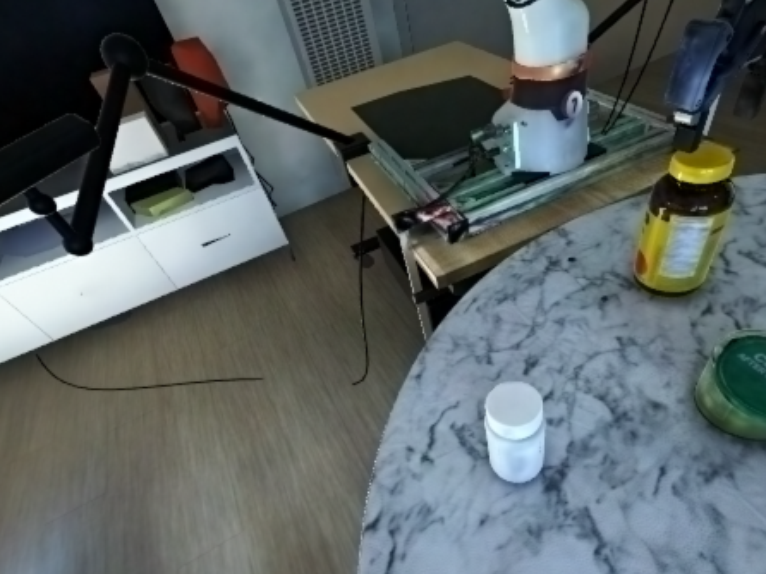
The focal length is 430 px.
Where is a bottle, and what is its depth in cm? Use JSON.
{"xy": [682, 232], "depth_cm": 45.7}
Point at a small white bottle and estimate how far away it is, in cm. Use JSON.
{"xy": [516, 452], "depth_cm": 35.8}
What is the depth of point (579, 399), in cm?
45.3
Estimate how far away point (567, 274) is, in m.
0.59
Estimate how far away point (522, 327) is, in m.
0.54
